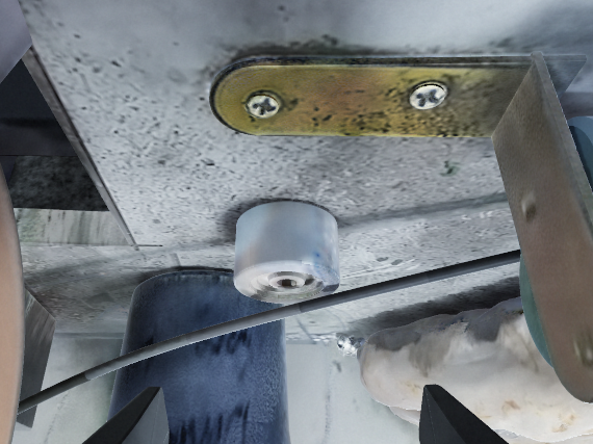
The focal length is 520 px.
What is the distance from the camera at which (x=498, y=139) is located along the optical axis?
114 millimetres

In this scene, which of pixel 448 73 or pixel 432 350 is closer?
pixel 448 73

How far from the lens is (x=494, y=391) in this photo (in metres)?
0.184

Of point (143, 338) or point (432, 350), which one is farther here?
point (432, 350)

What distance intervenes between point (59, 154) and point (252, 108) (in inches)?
5.62

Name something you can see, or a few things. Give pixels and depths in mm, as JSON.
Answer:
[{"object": "dark grey cord", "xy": [89, 372], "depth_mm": 160}, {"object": "short grey cylinder", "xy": [287, 241], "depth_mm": 138}]

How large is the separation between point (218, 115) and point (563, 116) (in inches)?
2.60

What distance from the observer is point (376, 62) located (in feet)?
0.323

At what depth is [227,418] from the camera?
0.160 meters

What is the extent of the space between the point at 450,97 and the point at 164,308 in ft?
0.389

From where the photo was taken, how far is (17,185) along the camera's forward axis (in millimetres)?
179

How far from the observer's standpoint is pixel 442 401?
3.70 inches

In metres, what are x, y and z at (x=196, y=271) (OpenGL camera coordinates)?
(-0.036, -0.018, -0.183)

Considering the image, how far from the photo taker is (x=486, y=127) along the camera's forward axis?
0.115m

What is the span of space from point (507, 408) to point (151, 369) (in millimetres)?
123

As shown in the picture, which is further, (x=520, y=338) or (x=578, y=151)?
(x=520, y=338)

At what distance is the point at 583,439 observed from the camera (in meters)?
0.207

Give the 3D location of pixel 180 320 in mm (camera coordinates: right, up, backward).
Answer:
(-39, -33, -174)
